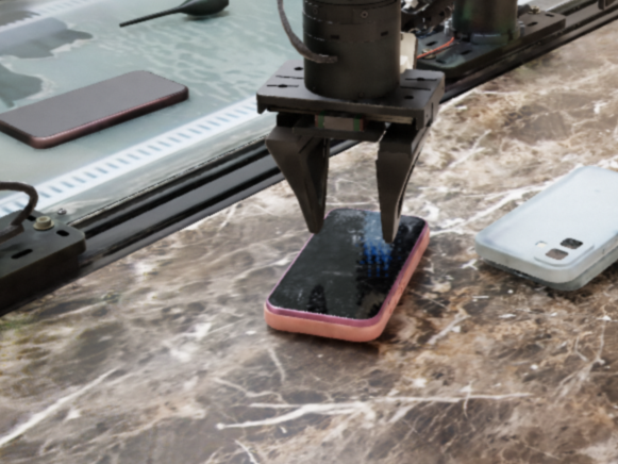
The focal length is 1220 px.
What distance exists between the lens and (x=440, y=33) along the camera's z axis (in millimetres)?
1173

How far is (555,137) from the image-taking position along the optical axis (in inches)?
39.17

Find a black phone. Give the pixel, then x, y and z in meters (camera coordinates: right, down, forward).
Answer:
[352,274], at (0.028, 0.027, 0.769)

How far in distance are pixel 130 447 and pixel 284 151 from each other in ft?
0.64

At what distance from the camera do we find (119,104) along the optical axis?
103.7cm

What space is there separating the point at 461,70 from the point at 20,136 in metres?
0.39

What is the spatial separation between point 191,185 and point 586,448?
40.9 centimetres

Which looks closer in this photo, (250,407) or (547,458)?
(547,458)

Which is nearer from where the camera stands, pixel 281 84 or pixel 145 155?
pixel 281 84

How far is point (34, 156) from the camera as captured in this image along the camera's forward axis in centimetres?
96.7

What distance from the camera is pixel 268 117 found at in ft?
3.38

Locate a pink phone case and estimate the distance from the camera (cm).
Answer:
(316, 330), 72.8 cm

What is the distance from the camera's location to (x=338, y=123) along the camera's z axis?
703 mm

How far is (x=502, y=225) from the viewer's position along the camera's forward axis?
816 mm

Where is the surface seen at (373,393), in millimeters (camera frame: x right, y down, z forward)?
(36, 90, 683)

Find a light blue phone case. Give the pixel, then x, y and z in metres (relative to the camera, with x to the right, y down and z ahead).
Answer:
(584, 203), at (0.190, -0.019, 0.838)

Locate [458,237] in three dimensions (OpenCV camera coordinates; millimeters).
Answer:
(104, 4, 845)

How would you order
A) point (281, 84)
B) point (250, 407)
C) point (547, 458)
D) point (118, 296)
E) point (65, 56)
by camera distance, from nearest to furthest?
1. point (547, 458)
2. point (250, 407)
3. point (281, 84)
4. point (118, 296)
5. point (65, 56)

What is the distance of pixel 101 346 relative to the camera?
73.2 cm

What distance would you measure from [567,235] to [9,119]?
48.0 cm
